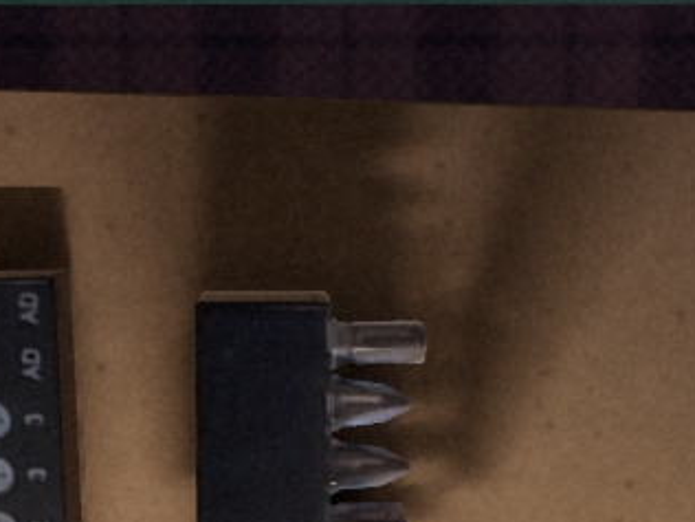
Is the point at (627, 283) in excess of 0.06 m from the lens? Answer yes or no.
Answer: yes
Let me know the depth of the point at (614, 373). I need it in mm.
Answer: about 136 mm
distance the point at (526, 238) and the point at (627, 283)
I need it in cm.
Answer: about 2 cm
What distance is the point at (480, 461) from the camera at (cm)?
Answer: about 14 cm
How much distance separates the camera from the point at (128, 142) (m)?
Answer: about 0.13 m
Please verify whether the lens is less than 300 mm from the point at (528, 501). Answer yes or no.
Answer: yes
